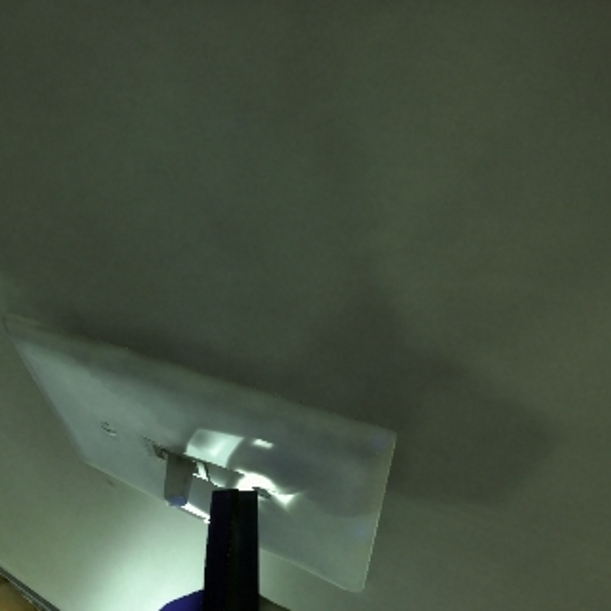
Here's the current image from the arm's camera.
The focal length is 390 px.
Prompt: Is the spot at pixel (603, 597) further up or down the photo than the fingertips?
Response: down

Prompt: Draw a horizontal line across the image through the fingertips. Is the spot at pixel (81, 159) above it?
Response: yep

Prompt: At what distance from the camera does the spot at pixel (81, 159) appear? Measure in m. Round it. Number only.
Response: 0.08

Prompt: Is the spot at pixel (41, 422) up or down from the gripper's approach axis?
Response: down

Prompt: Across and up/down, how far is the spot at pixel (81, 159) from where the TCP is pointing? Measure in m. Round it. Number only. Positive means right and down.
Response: (-0.03, -0.10)

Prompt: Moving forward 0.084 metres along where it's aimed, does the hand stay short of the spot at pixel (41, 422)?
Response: nope

